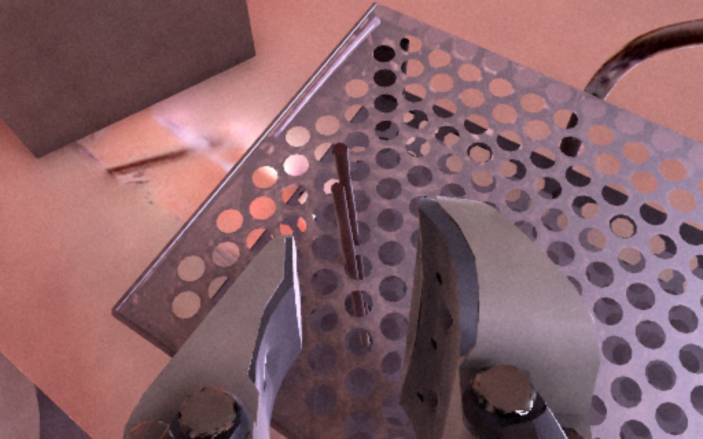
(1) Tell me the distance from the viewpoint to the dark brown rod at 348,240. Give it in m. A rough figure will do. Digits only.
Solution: 0.15
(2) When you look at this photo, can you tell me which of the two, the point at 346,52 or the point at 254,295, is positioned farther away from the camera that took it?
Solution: point at 346,52
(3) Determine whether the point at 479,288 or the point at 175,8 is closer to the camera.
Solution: point at 479,288
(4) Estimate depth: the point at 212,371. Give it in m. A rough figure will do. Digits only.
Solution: 0.09
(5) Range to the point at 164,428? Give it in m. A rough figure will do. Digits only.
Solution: 0.08
